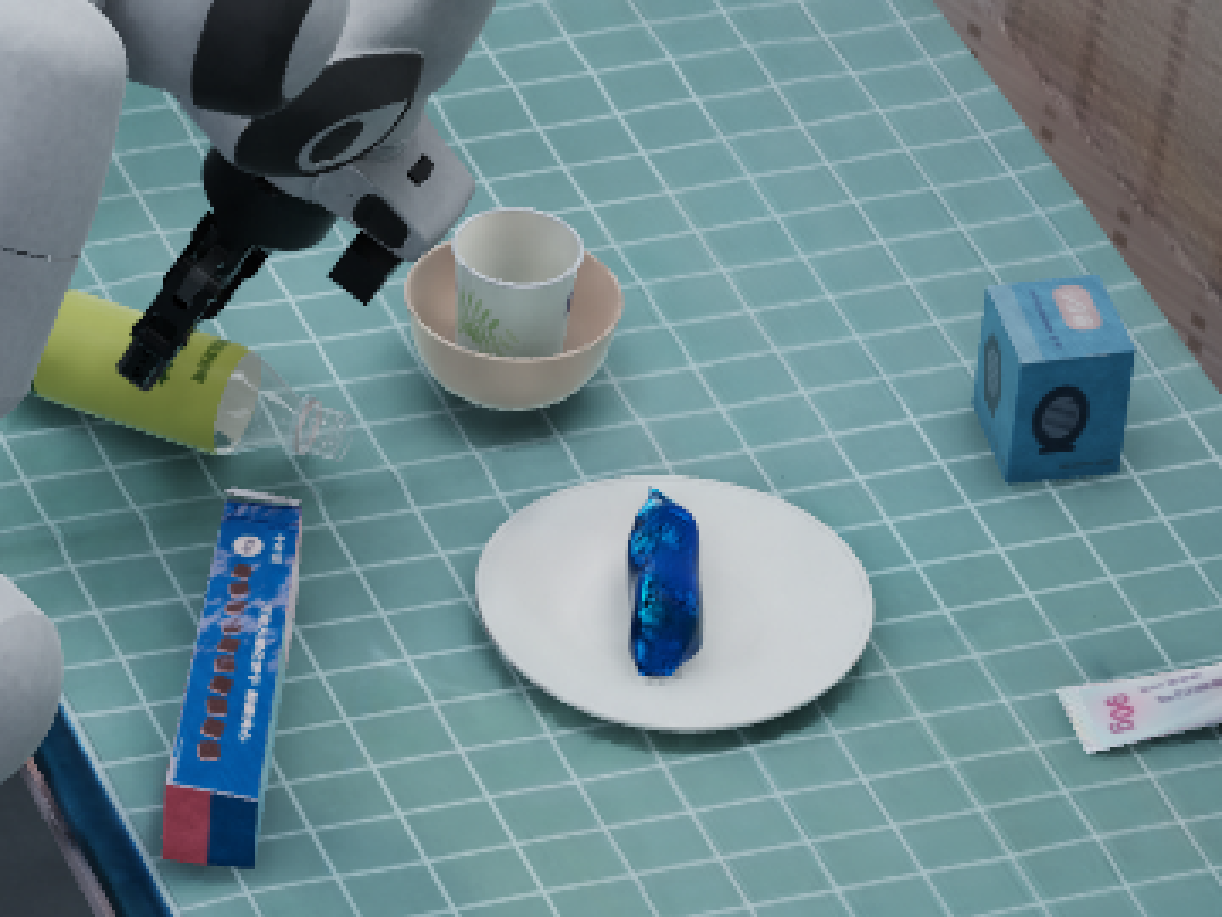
The breadth of the long cookie box located at 242,677 is about 0.05 meters.
